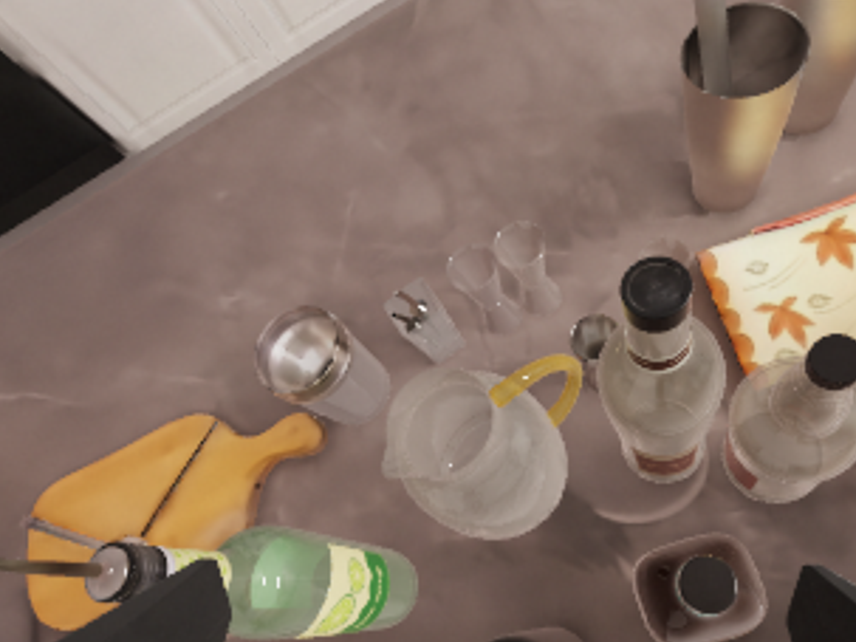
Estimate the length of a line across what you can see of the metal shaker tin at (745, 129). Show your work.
Real size ≈ 17.3 cm
Endpoints: (745, 2), (745, 205)
Size in the image = 205 − 2 = 203 px
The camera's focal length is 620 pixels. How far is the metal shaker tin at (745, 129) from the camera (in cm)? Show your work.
Depth = focal length × real size / size in the image = 620 × 17.3 / 203 = 52.8 cm
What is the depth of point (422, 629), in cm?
55.9
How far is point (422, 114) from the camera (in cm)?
75.9
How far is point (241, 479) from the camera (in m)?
0.643
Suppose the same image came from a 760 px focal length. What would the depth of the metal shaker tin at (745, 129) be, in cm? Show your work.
Depth = focal length × real size / size in the image = 760 × 17.3 / 203 = 64.8 cm
